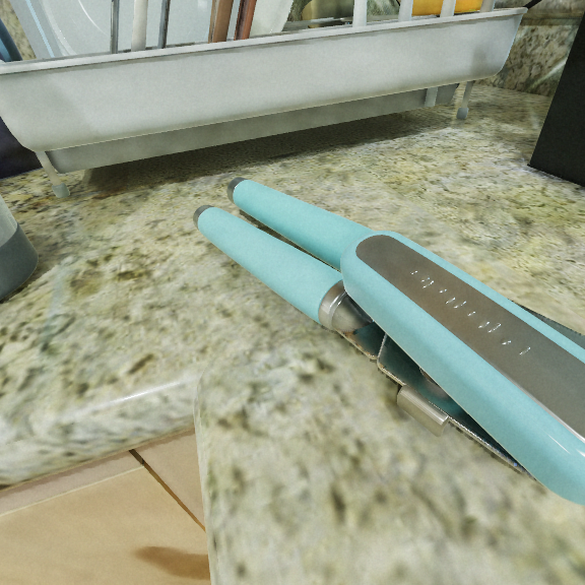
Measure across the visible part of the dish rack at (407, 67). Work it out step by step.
True span ≈ 38.6 cm
Edge pixels: (11, 132), (514, 37)
Apparent span = √((514 − 11)² + (132 − 37)²) = 512 px
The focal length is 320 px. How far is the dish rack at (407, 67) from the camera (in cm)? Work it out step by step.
Distance from the camera = focal length × true span / apparent span = 320 × 38.6 / 512 = 24.1 cm
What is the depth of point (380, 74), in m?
0.251
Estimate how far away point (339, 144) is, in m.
0.327
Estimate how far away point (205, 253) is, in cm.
19.3
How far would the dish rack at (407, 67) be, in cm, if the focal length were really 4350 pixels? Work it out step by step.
Distance from the camera = focal length × true span / apparent span = 4350 × 38.6 / 512 = 327.9 cm
